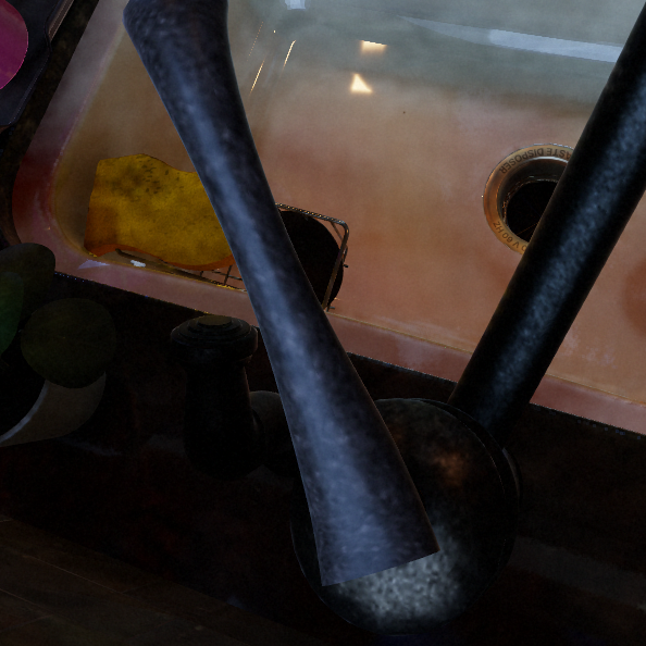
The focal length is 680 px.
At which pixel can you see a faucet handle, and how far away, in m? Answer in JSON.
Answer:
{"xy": [163, 24], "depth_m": 0.100}

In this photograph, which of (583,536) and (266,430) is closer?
(266,430)

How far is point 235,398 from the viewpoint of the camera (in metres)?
0.27

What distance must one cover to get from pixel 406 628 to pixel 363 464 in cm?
4.3

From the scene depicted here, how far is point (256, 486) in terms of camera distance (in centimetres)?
38.7

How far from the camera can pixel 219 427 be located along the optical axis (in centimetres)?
27.1

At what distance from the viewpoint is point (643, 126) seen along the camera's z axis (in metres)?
0.15

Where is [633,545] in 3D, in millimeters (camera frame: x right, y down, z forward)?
(151, 107, 332)

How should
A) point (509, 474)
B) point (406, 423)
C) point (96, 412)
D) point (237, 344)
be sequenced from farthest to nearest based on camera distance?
point (96, 412) > point (237, 344) > point (509, 474) > point (406, 423)

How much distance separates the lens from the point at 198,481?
15.58 inches

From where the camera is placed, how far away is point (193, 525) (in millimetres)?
392

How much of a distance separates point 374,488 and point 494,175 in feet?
1.83

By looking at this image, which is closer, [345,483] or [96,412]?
[345,483]

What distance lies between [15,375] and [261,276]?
0.31 meters

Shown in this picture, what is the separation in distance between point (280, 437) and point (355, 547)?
0.20 meters

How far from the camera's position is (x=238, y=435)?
27.6 centimetres

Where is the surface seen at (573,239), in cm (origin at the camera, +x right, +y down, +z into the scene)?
(6.7, -2.2, 17.3)

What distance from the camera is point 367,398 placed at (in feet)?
0.38

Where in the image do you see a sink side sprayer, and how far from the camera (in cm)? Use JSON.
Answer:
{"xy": [222, 351], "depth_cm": 26.2}

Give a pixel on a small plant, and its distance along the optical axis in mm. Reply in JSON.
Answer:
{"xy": [3, 397], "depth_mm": 374}
